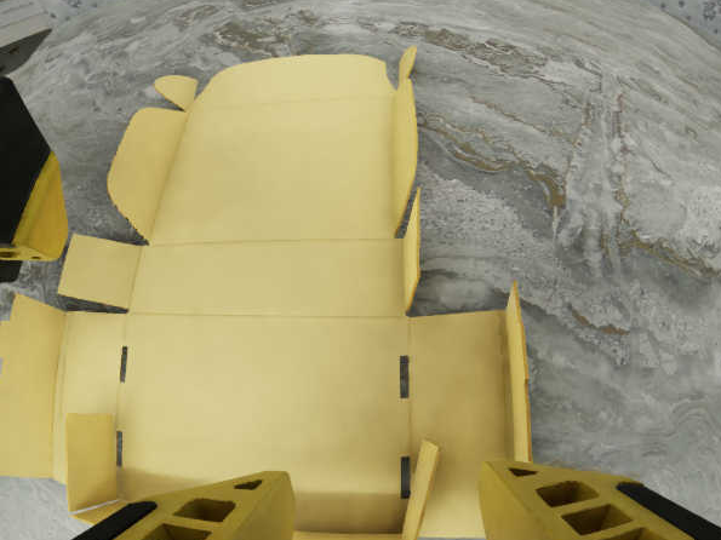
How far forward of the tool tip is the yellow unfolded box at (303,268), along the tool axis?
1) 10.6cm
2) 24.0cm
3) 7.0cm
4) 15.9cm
1) 10.6cm
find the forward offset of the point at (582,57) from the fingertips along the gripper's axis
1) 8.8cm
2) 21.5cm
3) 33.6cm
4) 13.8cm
2) 21.5cm
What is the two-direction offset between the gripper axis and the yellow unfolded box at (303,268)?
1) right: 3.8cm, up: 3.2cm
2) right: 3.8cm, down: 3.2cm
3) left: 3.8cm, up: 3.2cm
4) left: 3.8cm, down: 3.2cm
3) left: 3.8cm, up: 3.2cm
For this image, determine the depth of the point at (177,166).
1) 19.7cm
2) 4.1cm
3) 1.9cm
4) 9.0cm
1) 19.7cm
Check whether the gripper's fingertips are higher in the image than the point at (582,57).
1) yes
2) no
2) no
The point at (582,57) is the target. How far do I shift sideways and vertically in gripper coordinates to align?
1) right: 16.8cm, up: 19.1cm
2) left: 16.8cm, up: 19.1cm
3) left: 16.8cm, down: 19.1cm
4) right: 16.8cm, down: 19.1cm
1) right: 16.8cm, up: 19.1cm
